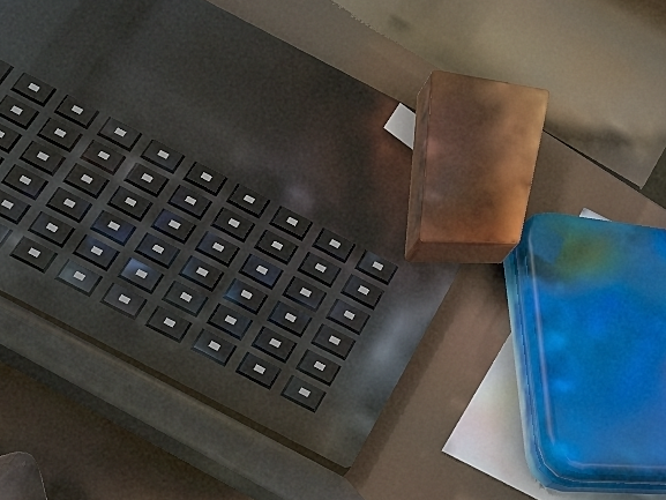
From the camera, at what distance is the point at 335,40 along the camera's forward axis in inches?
32.45

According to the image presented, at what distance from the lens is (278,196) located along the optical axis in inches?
30.06

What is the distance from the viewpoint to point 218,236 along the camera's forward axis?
0.748 meters

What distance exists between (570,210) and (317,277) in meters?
0.147

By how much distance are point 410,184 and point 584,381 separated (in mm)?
126

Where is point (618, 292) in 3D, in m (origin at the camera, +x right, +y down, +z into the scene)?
(0.134, 0.020, 0.770)

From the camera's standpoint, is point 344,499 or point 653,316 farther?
point 653,316

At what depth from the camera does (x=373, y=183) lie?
2.557 ft

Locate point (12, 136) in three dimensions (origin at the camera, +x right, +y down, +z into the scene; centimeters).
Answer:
(-14.6, -5.1, 73.9)

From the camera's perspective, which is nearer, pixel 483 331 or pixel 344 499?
pixel 344 499

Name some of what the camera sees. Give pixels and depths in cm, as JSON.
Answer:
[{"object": "blue case", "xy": [588, 373], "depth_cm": 74.8}, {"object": "orange-brown block", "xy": [454, 119], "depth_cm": 77.4}]

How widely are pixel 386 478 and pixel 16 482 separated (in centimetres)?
17.2

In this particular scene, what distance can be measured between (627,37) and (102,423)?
0.357m

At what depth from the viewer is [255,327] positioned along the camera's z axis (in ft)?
2.408

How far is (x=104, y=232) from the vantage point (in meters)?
0.732

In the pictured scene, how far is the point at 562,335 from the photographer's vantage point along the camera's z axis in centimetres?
75.3

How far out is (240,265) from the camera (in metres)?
0.744

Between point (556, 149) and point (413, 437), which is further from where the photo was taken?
point (556, 149)
